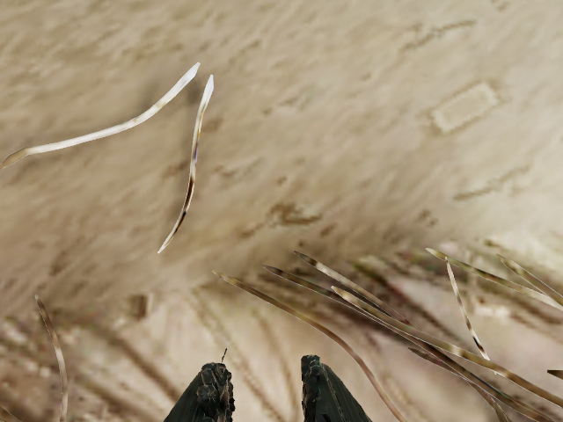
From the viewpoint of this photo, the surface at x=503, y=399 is 17.8 cm away.
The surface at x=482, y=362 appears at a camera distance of 16.2 cm.
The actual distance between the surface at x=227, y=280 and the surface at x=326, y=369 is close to 10.1 cm.
